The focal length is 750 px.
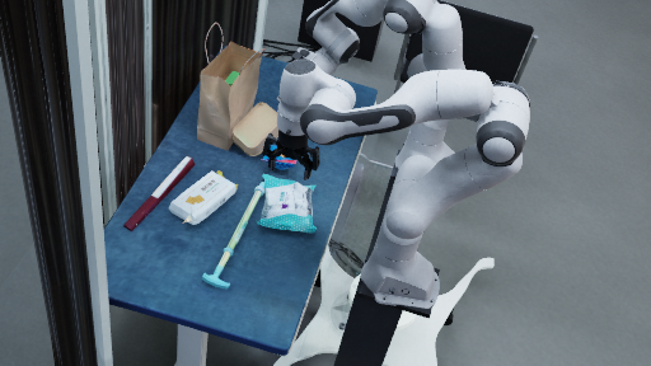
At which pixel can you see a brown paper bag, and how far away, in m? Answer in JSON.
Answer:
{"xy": [218, 123], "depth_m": 2.343}

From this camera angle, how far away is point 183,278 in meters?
2.023

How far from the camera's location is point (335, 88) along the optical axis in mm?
1729

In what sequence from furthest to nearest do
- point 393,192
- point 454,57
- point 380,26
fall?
point 380,26 > point 454,57 > point 393,192

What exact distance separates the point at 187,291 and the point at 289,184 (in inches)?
19.02

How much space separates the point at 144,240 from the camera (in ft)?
6.871

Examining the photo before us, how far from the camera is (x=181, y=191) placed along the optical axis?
2249 mm

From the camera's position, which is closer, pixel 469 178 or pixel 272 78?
pixel 469 178

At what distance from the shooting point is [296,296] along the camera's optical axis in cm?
203.8

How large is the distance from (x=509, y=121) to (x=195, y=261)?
952mm

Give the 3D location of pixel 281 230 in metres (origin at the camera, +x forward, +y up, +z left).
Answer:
(2.199, -0.139, 0.128)

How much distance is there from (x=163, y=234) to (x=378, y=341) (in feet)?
2.284

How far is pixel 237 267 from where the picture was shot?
2.078 metres

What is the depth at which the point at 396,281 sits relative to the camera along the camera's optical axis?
6.640 ft

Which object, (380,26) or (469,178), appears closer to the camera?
(469,178)

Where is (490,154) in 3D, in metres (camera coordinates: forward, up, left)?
(1.606, 0.061, -0.352)

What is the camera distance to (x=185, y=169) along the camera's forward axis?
2.293 m

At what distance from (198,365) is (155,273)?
425 millimetres
